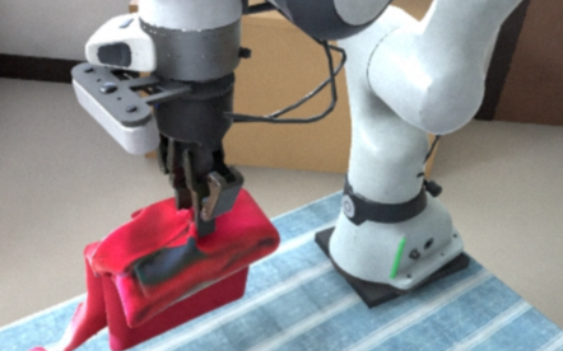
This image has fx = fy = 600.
(1) What's the straight distance from pixel (371, 239) over to pixel (320, 1)? (Unit: mm)
Solution: approx. 514 mm
(2) Quick one: depth of pixel (401, 69)? (Unit: mm)
Solution: approx. 692 mm
(3) Does pixel (320, 238) or pixel (535, 97) sit farther from the camera?
Solution: pixel (535, 97)
(4) From the camera, how far is pixel (396, 321)? (Unit: mm)
Solution: approx. 887 mm
(5) Pixel (396, 321) from pixel (535, 97), distance? (Unit: mm)
Solution: approx. 1707 mm
(6) Is pixel (320, 1) or pixel (554, 8) the nearer one?
Solution: pixel (320, 1)
(7) Let me know the depth of pixel (371, 239). (Unit: mm)
Solution: approx. 882 mm
(8) If you stretched a string from pixel (401, 69) straight to pixel (554, 8), how long would it be? (Unit: mm)
Solution: approx. 1682 mm
